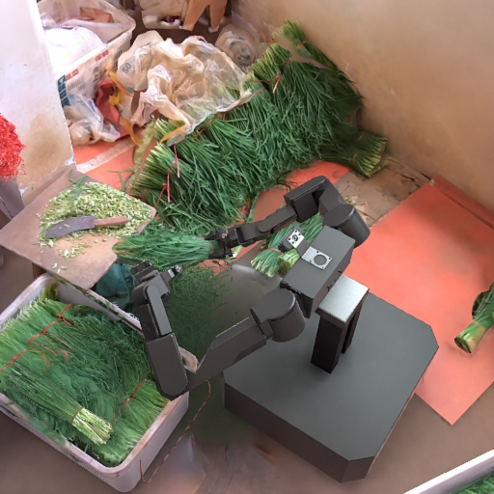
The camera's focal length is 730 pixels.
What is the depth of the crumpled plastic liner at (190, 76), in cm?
323.3
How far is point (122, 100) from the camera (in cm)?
343.4
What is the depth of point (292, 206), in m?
2.63
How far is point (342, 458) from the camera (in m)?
2.34
